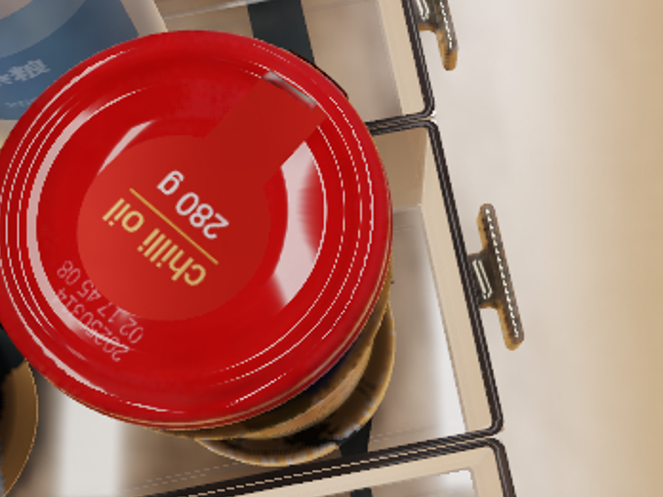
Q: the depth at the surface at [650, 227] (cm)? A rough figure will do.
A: about 29 cm
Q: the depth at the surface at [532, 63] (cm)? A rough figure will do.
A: about 31 cm
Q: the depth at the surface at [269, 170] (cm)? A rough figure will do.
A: about 16 cm
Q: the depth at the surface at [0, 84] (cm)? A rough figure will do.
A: about 22 cm
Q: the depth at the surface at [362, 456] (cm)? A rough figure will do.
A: about 22 cm
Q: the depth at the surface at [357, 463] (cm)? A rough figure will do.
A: about 22 cm
